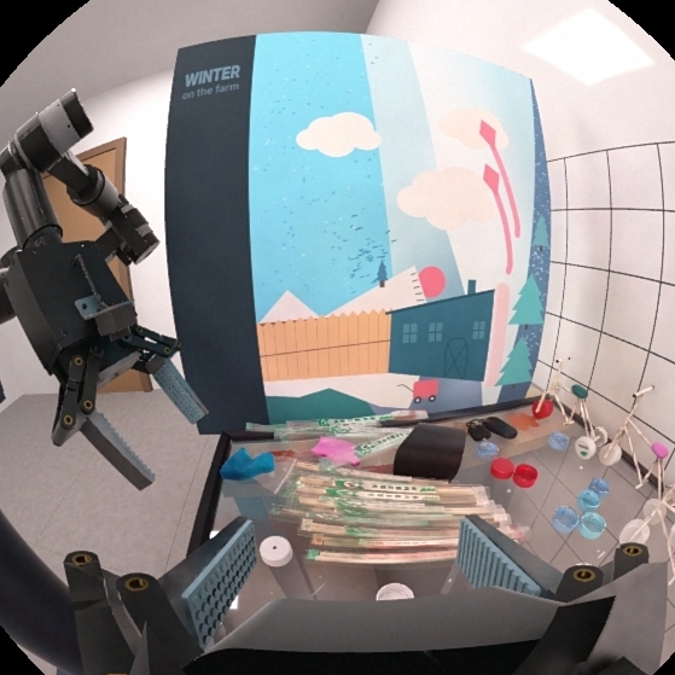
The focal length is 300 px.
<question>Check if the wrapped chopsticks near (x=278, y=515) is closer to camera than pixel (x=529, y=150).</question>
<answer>yes</answer>
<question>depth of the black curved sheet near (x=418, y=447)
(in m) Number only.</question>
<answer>0.322</answer>
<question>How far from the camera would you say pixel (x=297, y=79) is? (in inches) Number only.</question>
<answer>11.9</answer>
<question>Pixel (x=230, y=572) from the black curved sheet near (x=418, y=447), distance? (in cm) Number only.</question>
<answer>28.4</answer>
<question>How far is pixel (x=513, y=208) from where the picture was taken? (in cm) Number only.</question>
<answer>38.3</answer>
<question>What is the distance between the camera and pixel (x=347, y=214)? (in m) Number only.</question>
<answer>0.366</answer>
